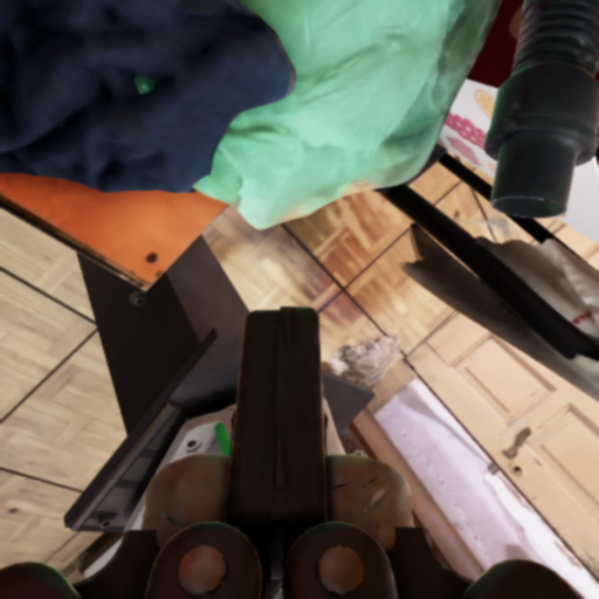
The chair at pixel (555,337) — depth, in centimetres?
roughly 53.7 cm
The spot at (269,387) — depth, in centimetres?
roughly 7.8 cm
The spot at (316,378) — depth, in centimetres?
roughly 7.9 cm
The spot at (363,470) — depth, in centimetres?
roughly 7.0 cm
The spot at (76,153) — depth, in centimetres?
roughly 26.4 cm
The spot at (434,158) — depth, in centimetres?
roughly 69.1 cm
